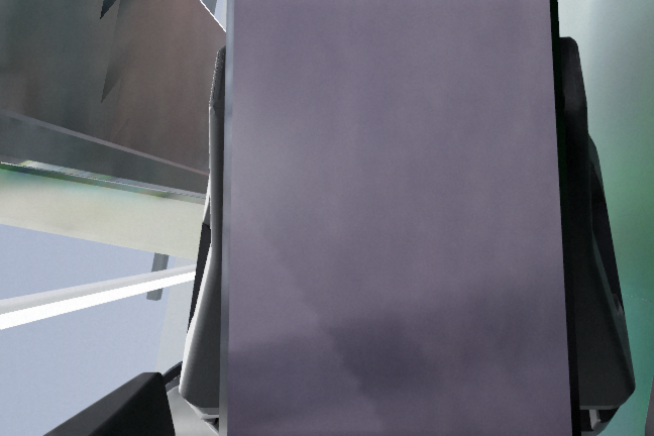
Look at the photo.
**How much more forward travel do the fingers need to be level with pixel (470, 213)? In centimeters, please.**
1.4 cm

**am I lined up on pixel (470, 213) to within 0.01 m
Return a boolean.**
false

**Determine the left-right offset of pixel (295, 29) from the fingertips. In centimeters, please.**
1.8 cm left

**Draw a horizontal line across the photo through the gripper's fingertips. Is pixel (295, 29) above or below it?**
above

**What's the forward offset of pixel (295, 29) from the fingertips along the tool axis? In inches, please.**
1.2 in

